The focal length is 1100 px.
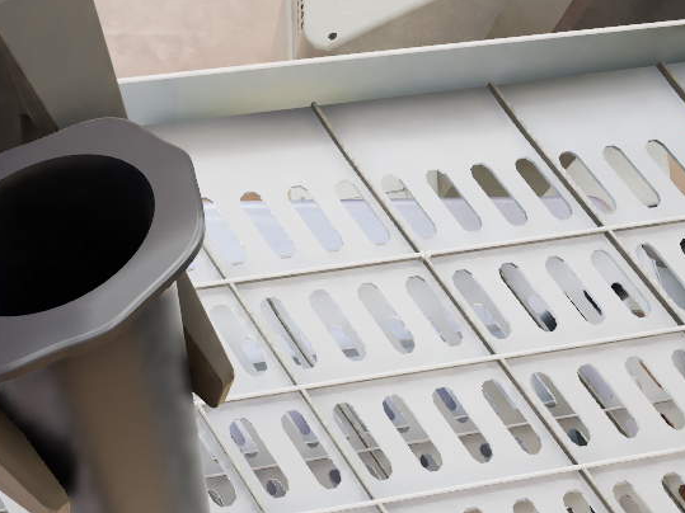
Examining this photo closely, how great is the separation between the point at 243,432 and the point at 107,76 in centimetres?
70.8

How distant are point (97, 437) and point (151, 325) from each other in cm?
2.2

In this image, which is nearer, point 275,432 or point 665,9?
point 275,432

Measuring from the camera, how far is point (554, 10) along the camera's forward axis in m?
0.994

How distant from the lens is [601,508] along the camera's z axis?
37.2cm

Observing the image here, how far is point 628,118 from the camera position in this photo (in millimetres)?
436

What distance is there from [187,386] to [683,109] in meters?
0.312

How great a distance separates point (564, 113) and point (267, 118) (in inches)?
4.59

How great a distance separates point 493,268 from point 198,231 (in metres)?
0.262

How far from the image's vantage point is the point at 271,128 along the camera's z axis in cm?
41.4

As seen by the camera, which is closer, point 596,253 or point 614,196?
point 614,196

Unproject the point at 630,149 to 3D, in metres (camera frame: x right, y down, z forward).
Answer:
(0.111, -0.042, 0.430)

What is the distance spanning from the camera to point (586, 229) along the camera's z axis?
409mm

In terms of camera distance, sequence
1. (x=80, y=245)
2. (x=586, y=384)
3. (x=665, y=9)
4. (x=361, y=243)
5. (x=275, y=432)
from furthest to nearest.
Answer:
(x=665, y=9), (x=586, y=384), (x=361, y=243), (x=275, y=432), (x=80, y=245)

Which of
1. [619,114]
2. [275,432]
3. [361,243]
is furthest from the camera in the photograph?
[619,114]

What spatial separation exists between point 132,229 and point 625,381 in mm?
259

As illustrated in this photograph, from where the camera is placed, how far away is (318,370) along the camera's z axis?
37.9 centimetres

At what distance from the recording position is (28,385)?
15.7 centimetres

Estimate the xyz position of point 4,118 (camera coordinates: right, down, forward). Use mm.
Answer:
(-63, -26, 202)

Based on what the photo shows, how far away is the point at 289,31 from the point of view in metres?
1.429

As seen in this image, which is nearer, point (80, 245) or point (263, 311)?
point (80, 245)

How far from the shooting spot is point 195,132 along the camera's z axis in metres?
0.409

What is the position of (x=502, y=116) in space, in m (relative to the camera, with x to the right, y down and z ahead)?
(0.062, -0.054, 0.430)
